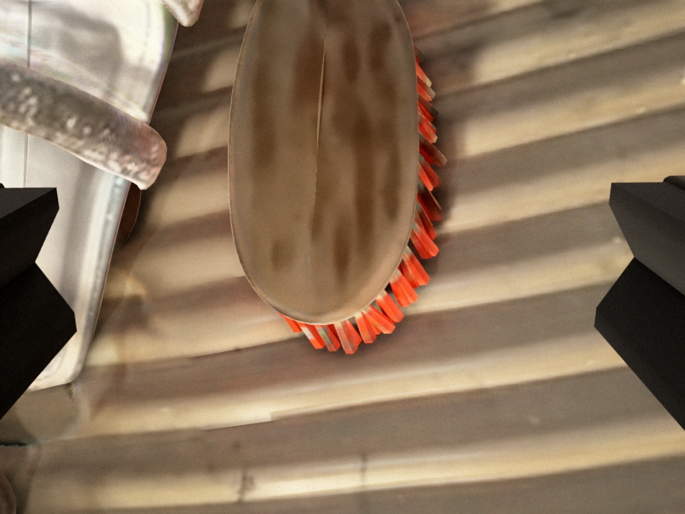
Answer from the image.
what is distance of pixel x=241, y=194 to the camera
Don't use digits.

Twenty-one centimetres

Measure how far pixel x=227, y=317 and the wooden scrub brush located at x=296, y=144 are from each other. Don't use digits.

Seven centimetres

Need depth of the wooden scrub brush located at x=296, y=144 from the camera. Don't use digits.

Twenty-one centimetres

